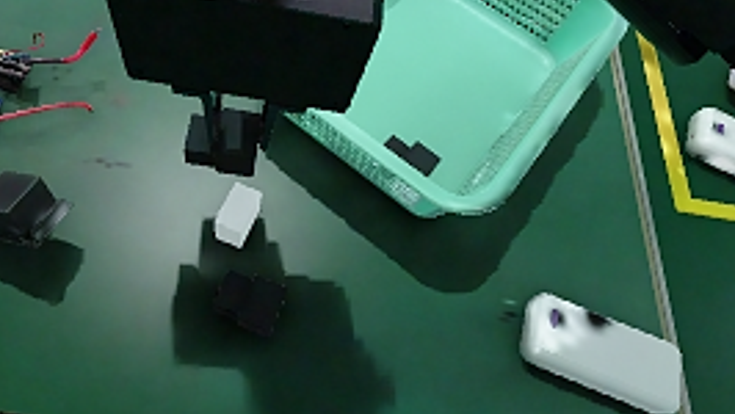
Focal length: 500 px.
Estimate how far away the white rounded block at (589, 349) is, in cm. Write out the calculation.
True size ≈ 15.3 cm
Edges: (525, 324), (679, 385)
Size in pixels = √((679 - 525)² + (385 - 324)²) = 166 px
Distance = focal length × true size / size in pixels = 500 × 15.3 / 166 = 46.1 cm
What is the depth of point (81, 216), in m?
0.52
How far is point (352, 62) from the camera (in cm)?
29.8
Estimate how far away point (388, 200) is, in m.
0.57
